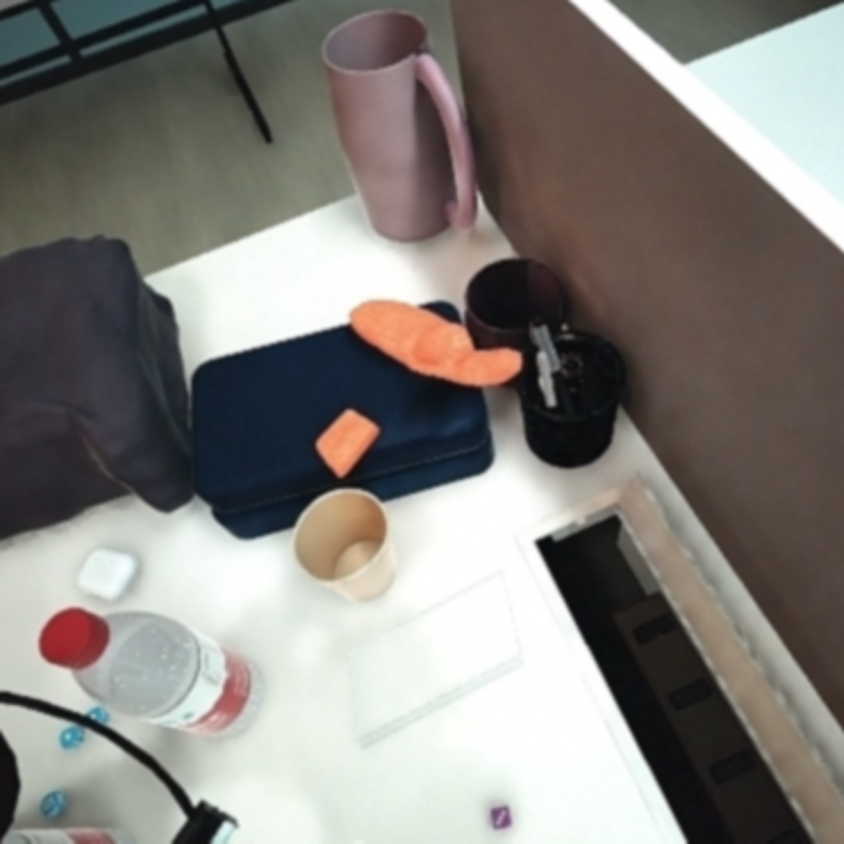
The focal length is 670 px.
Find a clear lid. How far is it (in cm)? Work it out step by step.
Position in the image: (447, 656)
Endpoints: (352, 700), (513, 616)
Apparent span = sqrt((513 - 352)**2 + (700 - 616)**2) = 182 px
Real span ~ 14.3 cm
Distance = focal length * real span / apparent span = 670 * 14.3 / 182 = 52.6 cm
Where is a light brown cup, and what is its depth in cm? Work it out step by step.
Position in the image: (331, 533)
Endpoints: (343, 489), (343, 593)
Apparent span = 593 - 489 = 104 px
Real span ~ 8.1 cm
Distance = focal length * real span / apparent span = 670 * 8.1 / 104 = 52.2 cm
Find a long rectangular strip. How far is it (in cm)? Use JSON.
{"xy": [806, 765], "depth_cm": 44.6}
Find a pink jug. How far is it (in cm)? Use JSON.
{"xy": [419, 126], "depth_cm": 67.4}
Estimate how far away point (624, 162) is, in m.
0.43
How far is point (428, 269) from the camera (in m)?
0.78
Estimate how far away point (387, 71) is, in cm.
62.3
